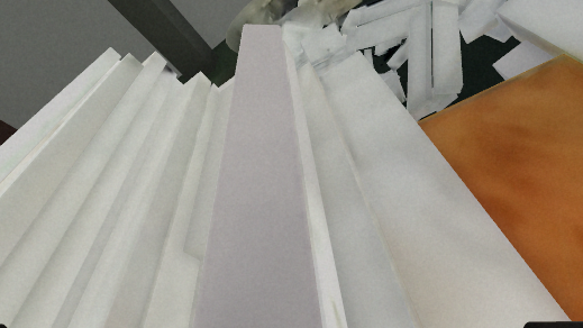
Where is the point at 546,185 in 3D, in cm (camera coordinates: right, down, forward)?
(24.7, 2.2, 28.6)

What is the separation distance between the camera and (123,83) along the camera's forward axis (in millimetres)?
347

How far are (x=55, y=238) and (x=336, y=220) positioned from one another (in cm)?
23.9

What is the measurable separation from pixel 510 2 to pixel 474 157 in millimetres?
289

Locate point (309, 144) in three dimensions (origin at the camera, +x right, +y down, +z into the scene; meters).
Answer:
(0.018, -0.022, 0.309)

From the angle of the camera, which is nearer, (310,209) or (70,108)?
(310,209)

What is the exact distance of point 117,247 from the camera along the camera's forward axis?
0.213 metres

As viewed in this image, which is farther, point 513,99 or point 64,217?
point 513,99

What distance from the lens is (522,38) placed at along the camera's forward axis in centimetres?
46.8

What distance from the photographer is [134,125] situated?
33.9 cm

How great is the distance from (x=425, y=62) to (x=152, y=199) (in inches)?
42.02

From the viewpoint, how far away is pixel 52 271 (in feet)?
0.648

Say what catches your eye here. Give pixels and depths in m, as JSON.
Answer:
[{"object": "long white foam bar", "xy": [280, 318], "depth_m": 0.130}]

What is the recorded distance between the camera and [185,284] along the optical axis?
0.220m

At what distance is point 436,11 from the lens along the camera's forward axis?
107.1cm

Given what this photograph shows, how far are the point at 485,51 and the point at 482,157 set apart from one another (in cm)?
126.2

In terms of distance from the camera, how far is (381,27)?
1.508 meters

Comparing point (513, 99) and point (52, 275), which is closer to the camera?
point (52, 275)
